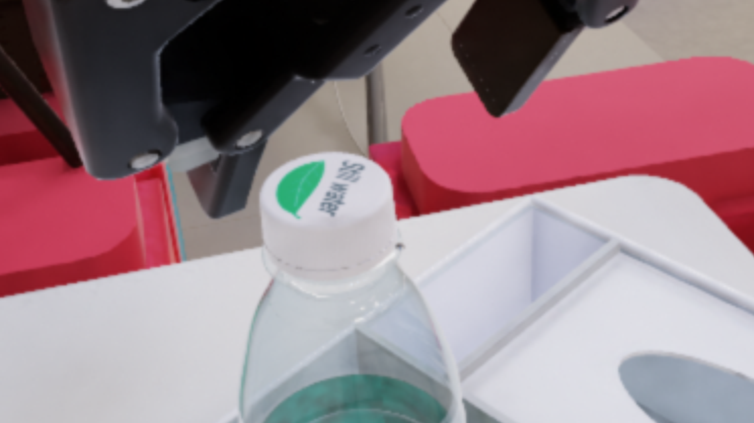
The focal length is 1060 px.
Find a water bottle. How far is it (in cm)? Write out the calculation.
Location: (323, 377)
Opposite edges: (237, 387), (459, 387)
Apparent size = 459 - 237 = 222 px
True size ≈ 5.8 cm
Distance from the camera = focal length * true size / apparent size = 1060 * 5.8 / 222 = 27.7 cm
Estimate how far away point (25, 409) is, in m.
0.460
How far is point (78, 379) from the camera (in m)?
0.474
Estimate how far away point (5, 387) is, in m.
0.473
